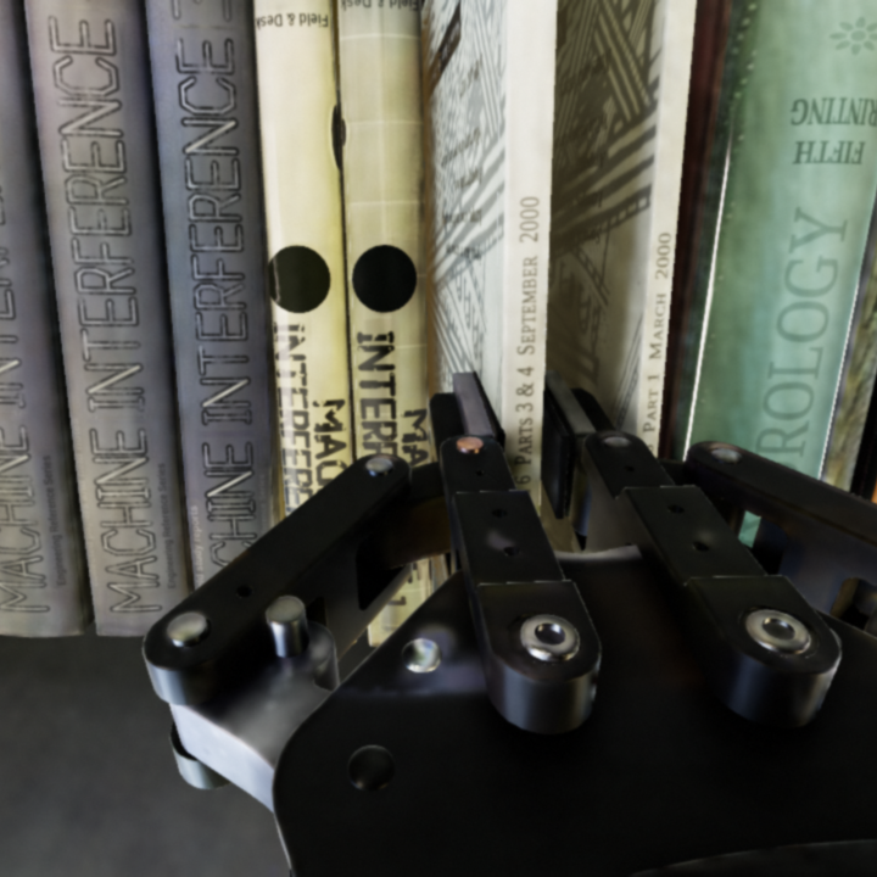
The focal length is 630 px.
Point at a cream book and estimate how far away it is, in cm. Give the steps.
Location: (385, 408)
Edge pixels: (346, 234), (426, 232)
Apparent size = √((426 - 346)² + (234 - 232)²) = 80 px
Physical size ≈ 2.9 cm
Distance = focal length · physical size / apparent size = 630 · 2.9 / 80 = 22.8 cm
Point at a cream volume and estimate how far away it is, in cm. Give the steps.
Location: (316, 431)
Edge pixels: (267, 258), (343, 254)
Apparent size = √((343 - 267)² + (258 - 254)²) = 76 px
Physical size ≈ 2.7 cm
Distance = focal length · physical size / apparent size = 630 · 2.7 / 76 = 22.4 cm
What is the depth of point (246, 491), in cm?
24.8
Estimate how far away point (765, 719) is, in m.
0.069
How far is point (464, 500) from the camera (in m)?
0.099
